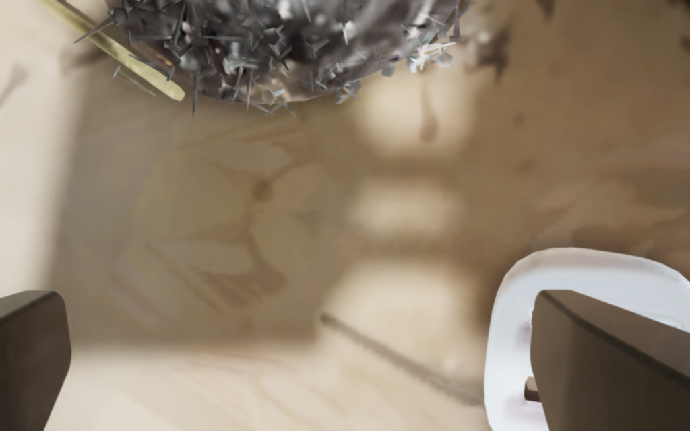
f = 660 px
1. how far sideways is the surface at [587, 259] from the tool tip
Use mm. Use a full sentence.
Centering the tool tip on the surface at [587, 259] calls for a sideways translation of 54 millimeters to the right.
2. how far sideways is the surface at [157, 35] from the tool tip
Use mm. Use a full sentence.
Centering the tool tip on the surface at [157, 35] calls for a sideways translation of 32 millimeters to the left.
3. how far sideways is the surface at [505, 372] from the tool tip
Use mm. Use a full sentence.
Centering the tool tip on the surface at [505, 372] calls for a sideways translation of 37 millimeters to the right.
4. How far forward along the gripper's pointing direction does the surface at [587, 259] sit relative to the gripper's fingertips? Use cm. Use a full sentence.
Depth-wise, along the approach, the surface at [587, 259] lies in front of the fingers by 4.8 centimeters.
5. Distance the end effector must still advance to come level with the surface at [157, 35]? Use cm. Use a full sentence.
Along where the gripper points, the separation between its tips and the surface at [157, 35] is 6.0 centimeters.
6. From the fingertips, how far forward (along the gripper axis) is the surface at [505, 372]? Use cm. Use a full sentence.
The remaining forward travel before the fingers are even with the surface at [505, 372] is 3.9 centimeters.
